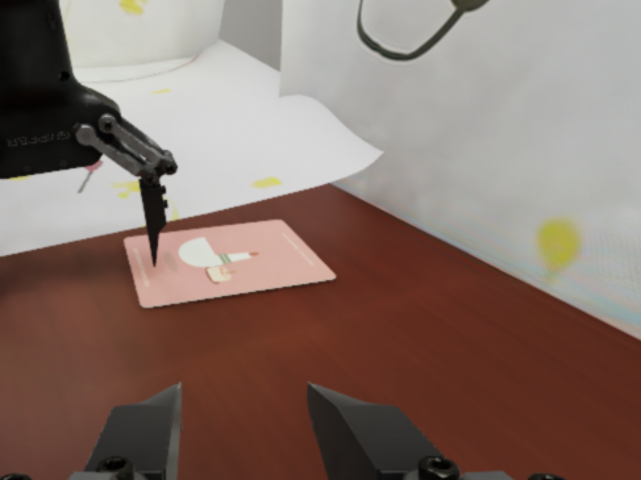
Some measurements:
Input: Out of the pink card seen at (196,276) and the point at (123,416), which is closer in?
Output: point at (123,416)
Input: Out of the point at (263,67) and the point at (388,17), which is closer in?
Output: point at (388,17)
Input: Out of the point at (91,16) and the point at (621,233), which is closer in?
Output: point at (621,233)
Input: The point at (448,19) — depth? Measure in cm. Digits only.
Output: 36.7
